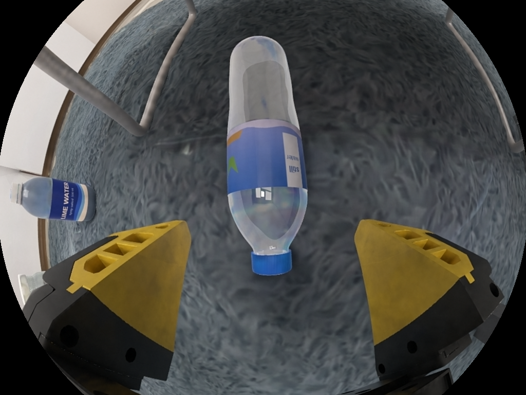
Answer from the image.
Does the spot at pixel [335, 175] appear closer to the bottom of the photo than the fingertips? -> No.
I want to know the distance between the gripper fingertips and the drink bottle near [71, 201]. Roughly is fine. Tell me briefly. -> 13 in in a straight line.
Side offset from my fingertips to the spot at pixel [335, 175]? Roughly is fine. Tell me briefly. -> Looks like 2 in to the right.
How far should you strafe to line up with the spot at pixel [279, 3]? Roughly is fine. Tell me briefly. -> From here, 1 in to the right.
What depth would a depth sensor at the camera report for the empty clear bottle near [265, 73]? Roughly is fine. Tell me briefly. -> Maybe 5 in.
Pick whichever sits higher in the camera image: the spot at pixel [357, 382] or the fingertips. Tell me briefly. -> The fingertips are higher in the camera image.
